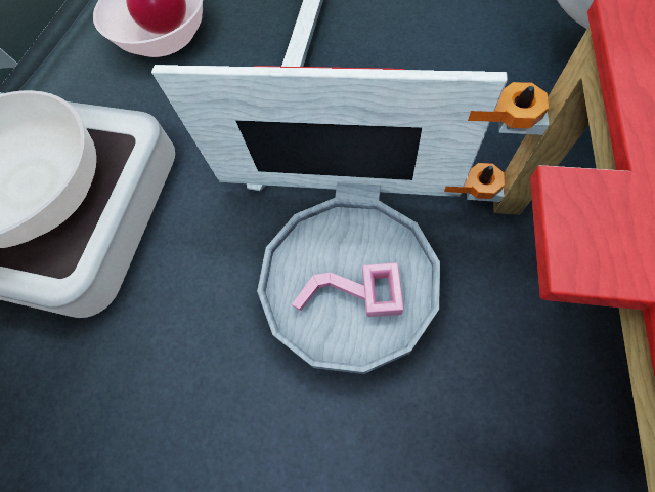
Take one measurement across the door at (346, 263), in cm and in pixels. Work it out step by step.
Real size ≈ 16.3 cm
Edges: (344, 372), (350, 67)
Size in pixels = sqrt((350 - 344)^2 + (372 - 67)^2) = 305 px
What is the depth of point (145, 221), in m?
0.300
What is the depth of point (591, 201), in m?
0.123
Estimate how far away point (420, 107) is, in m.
0.203
